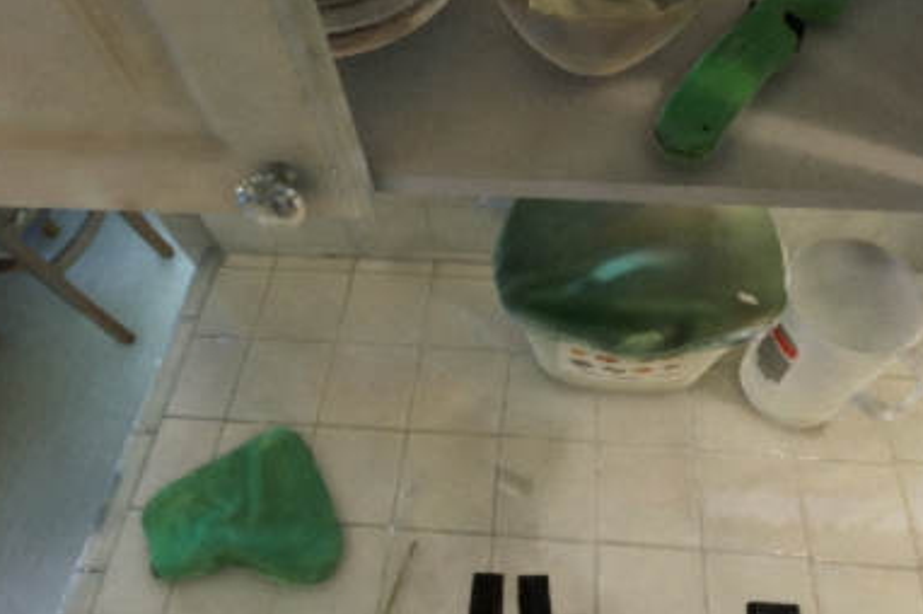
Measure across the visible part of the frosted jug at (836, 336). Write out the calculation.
Real span ~ 17.2 cm
Opposite edges: (828, 239), (843, 403)
Span in the image = sqrt((843 - 828)**2 + (403 - 239)**2) = 165 px
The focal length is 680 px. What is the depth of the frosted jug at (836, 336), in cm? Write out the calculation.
Distance from the camera = focal length * real span / span in the image = 680 * 17.2 / 165 = 70.9 cm
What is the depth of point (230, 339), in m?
0.88
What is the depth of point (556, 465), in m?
0.78
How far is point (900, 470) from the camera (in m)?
0.76
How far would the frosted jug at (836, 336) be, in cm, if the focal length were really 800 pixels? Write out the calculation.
Distance from the camera = focal length * real span / span in the image = 800 * 17.2 / 165 = 83.4 cm
